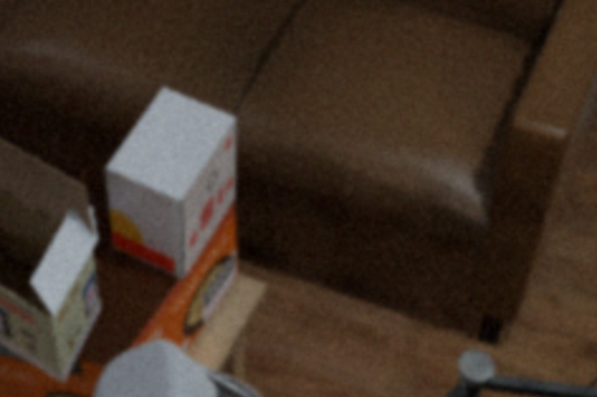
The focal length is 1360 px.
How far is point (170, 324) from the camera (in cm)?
229.8
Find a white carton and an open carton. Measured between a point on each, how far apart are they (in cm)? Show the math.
White carton: pixel (155, 201), depth ≈ 211.7 cm
Open carton: pixel (46, 287), depth ≈ 198.4 cm
Offset across the image ≈ 20.2 cm
Depth offset = 211.7 - 198.4 = 13.3 cm
Straight-line distance = √(offset across the image² + depth offset²) = √(20.2² + 13.3²) = 24.2 cm
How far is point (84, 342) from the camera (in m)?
2.176
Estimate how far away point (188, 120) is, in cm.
217.8
